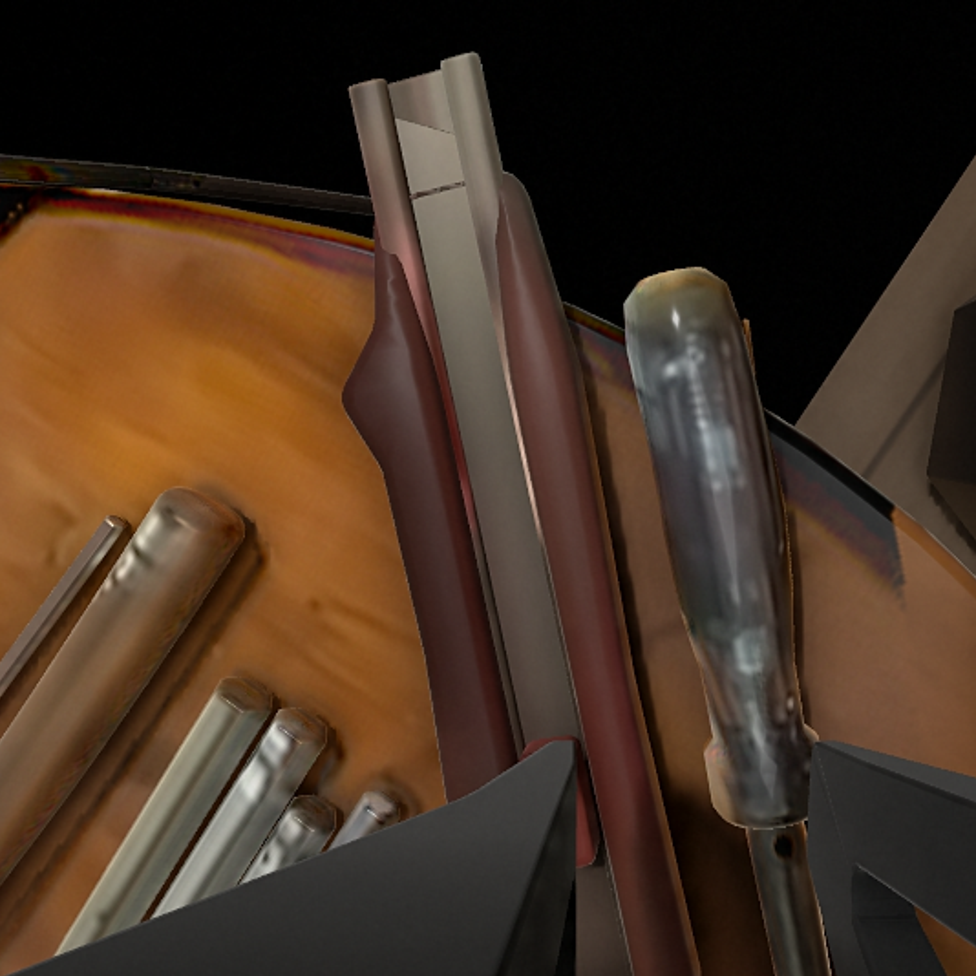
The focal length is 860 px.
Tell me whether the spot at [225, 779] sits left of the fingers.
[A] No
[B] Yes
B
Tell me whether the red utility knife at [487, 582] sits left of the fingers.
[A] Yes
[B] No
A
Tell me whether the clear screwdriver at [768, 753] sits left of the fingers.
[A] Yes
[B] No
B
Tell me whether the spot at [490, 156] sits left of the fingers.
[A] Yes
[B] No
A
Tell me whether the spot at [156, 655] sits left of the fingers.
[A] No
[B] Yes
B
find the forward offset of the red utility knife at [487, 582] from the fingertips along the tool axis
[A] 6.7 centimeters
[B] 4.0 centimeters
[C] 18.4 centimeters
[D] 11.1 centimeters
B
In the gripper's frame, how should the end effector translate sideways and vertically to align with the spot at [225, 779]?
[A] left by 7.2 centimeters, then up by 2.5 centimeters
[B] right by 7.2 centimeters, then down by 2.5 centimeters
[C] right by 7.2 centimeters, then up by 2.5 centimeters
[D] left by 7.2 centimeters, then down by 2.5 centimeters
D
